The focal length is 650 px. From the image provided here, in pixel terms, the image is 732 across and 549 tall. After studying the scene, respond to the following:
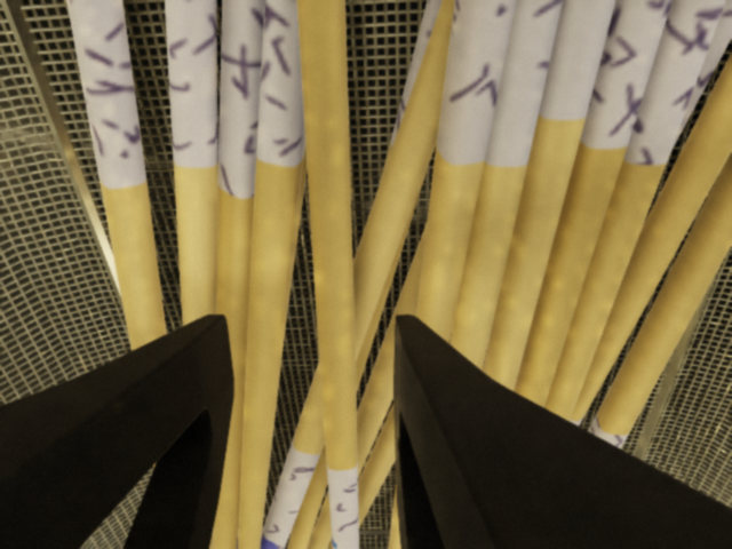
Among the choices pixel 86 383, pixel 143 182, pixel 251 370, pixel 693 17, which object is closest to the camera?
pixel 86 383

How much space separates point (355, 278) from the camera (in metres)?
0.115

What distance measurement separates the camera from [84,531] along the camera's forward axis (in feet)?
0.167

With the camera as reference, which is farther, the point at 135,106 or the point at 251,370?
the point at 251,370

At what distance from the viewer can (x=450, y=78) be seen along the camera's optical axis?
88mm

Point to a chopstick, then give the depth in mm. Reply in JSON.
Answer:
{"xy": [331, 212], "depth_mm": 98}

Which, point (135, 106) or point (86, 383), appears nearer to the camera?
point (86, 383)

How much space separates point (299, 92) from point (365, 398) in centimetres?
7.8

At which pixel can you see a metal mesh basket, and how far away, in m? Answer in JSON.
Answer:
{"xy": [62, 130], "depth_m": 0.110}

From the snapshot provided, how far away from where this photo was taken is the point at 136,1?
0.097 m

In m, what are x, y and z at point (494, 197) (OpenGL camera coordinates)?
(0.019, 0.012, -0.098)

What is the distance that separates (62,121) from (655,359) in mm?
118

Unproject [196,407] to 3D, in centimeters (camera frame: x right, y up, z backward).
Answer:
(-2.0, -1.6, -7.8)

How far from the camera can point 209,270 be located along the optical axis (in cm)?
11.6

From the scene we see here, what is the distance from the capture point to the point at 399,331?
8.3 cm

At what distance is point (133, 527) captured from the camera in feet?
0.256

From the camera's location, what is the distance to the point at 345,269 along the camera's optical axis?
0.349ft

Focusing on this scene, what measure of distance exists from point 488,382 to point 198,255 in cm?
6.7
